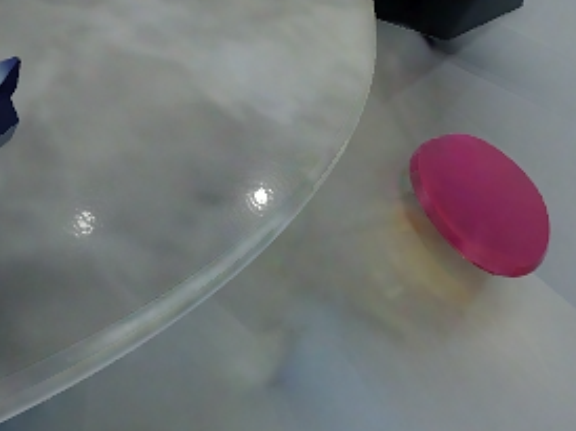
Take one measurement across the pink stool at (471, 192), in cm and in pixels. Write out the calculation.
Real span ≈ 19.3 cm
Edge pixels: (422, 144), (542, 263)
Apparent span = sqrt((542 - 422)^2 + (263 - 144)^2) = 169 px
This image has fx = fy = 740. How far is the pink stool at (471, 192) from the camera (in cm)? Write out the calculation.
Distance from the camera = focal length * real span / apparent span = 740 * 19.3 / 169 = 84.5 cm
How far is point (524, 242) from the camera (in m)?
0.850
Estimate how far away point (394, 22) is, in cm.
127.8
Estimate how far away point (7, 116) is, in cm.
15.1
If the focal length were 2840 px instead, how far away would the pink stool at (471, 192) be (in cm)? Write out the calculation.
Distance from the camera = focal length * real span / apparent span = 2840 * 19.3 / 169 = 324.3 cm
